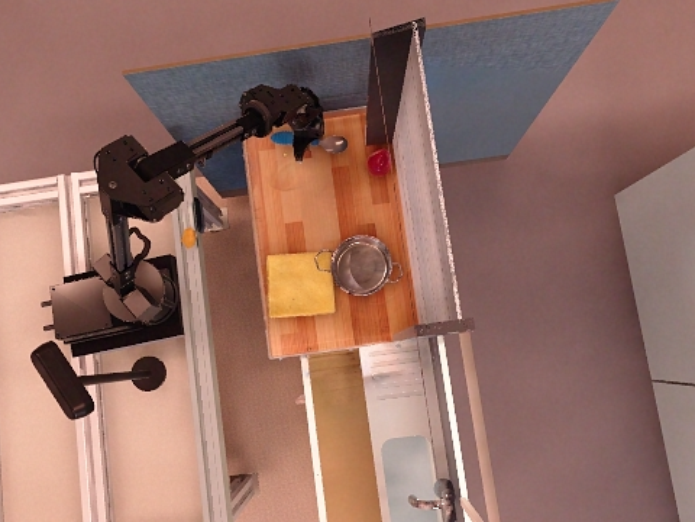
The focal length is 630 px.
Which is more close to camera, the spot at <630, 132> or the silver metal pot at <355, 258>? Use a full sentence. Looking at the spot at <630, 132> and the silver metal pot at <355, 258>, the camera sits closer to the silver metal pot at <355, 258>.
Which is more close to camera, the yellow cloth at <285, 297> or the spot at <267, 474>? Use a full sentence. Looking at the yellow cloth at <285, 297> and the spot at <267, 474>, the camera sits closer to the yellow cloth at <285, 297>.
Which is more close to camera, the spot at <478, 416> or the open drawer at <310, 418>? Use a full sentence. Looking at the spot at <478, 416> and the open drawer at <310, 418>, the camera sits closer to the spot at <478, 416>.
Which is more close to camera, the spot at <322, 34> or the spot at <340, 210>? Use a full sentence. Looking at the spot at <322, 34> and the spot at <340, 210>, the camera sits closer to the spot at <340, 210>.
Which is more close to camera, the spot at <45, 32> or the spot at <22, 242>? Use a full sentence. Looking at the spot at <45, 32> and the spot at <22, 242>, the camera sits closer to the spot at <22, 242>.
